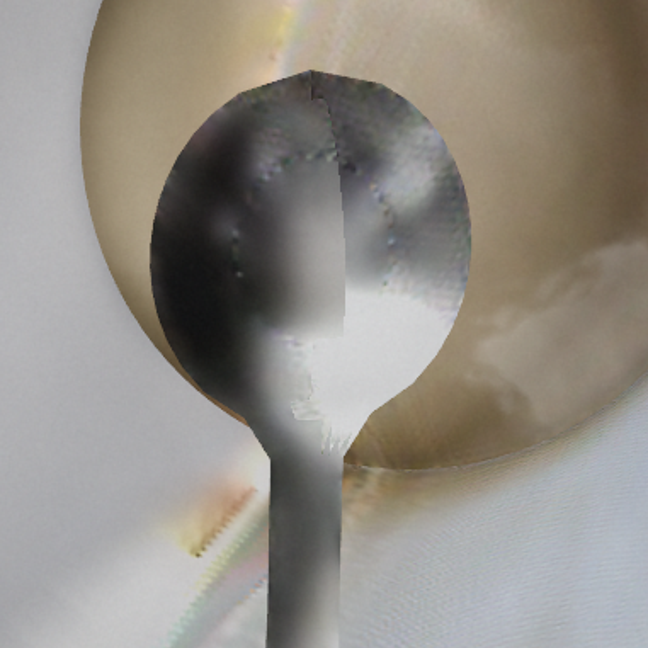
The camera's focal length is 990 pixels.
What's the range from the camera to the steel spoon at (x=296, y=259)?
The distance from the camera to the steel spoon at (x=296, y=259) is 135 mm.

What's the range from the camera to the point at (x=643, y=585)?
The distance from the camera to the point at (x=643, y=585) is 193 mm.

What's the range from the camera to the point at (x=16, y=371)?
The distance from the camera to the point at (x=16, y=371) is 192 mm.

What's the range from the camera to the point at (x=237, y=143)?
The distance from the camera to the point at (x=237, y=143) is 139 mm.

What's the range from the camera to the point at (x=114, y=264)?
The distance from the camera to the point at (x=114, y=264) is 246 mm.

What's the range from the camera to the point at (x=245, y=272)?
The distance from the camera to the point at (x=245, y=272) is 132 mm.

